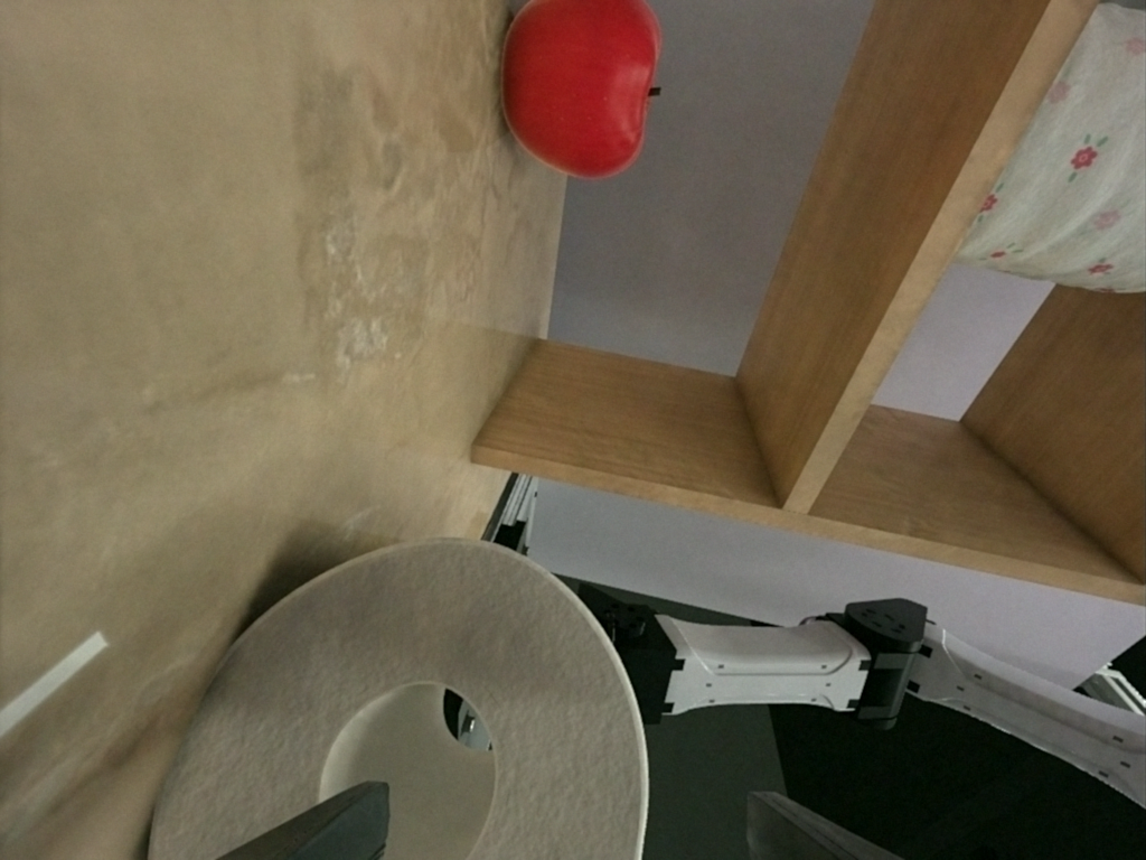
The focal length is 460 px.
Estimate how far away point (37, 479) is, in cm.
6.6
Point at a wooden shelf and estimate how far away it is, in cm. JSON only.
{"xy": [901, 120], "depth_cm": 23.7}
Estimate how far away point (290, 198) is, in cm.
10.2
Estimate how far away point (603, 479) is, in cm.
29.1
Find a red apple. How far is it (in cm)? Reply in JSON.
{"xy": [604, 67], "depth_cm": 19.1}
